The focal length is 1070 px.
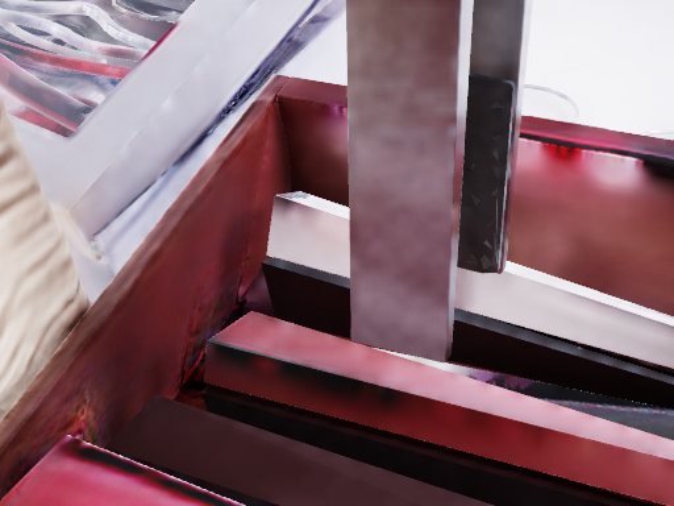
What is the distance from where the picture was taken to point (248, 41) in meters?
0.359

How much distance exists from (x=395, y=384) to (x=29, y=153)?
14.3 cm

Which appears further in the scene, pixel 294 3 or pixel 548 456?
pixel 294 3

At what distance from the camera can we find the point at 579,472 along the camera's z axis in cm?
25.2

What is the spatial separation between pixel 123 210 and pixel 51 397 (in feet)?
0.290

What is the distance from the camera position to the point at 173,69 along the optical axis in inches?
13.52

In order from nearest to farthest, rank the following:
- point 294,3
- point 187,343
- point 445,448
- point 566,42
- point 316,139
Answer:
point 445,448
point 187,343
point 316,139
point 294,3
point 566,42

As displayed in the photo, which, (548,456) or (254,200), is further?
(254,200)

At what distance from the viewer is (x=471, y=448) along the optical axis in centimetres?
26.2

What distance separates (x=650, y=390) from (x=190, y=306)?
0.132 m

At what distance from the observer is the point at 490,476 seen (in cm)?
26.1

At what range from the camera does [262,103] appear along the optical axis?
331 millimetres

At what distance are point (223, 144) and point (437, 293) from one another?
0.110 m

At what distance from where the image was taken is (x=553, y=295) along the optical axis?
0.954 ft

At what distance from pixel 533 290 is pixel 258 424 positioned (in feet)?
0.273

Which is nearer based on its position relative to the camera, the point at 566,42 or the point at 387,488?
the point at 387,488

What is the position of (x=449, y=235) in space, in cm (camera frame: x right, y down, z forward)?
(2.4, -0.4, 22.5)

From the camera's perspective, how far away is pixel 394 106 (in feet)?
0.706

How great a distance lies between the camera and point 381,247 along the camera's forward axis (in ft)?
0.766

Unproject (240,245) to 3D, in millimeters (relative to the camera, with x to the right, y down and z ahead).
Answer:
(-30, -2, 334)

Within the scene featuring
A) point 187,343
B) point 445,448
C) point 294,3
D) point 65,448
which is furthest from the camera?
point 294,3

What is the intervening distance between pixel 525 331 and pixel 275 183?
0.097 metres

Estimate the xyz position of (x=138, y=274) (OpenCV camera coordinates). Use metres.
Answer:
(-0.053, 0.006, 0.285)
